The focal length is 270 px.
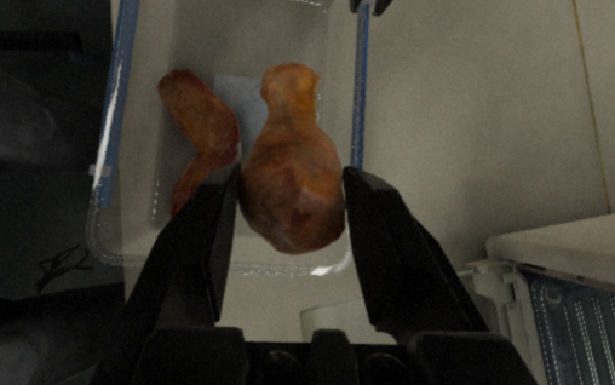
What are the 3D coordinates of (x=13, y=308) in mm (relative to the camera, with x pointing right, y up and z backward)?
(-298, -116, -247)

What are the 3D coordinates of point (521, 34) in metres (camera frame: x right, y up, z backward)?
(0.180, 0.137, -0.247)

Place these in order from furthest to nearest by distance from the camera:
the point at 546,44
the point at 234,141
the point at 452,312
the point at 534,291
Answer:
the point at 546,44, the point at 534,291, the point at 234,141, the point at 452,312

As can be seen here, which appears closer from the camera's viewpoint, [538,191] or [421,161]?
[421,161]

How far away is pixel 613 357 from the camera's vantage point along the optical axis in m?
0.204

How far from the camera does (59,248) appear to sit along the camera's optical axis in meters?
0.805

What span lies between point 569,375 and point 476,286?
78 millimetres

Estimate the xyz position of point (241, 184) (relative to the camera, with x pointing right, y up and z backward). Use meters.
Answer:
(-0.023, 0.003, -0.090)

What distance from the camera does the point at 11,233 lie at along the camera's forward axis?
2.532 feet

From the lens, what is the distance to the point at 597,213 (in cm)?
25.8

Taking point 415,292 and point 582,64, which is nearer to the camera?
point 415,292

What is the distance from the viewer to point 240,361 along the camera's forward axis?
0.025m

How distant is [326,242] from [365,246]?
1.5cm

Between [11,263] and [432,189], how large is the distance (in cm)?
120.0

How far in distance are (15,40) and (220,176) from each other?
1.086 meters

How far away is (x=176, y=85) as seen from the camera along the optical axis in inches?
6.08

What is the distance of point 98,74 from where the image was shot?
836mm

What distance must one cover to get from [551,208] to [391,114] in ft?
0.511

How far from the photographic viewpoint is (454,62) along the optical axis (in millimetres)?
231

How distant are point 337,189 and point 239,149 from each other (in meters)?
0.105

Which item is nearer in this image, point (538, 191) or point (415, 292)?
point (415, 292)

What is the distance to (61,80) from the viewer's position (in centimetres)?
80.8

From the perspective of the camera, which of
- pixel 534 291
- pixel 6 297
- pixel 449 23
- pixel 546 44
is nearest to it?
pixel 534 291
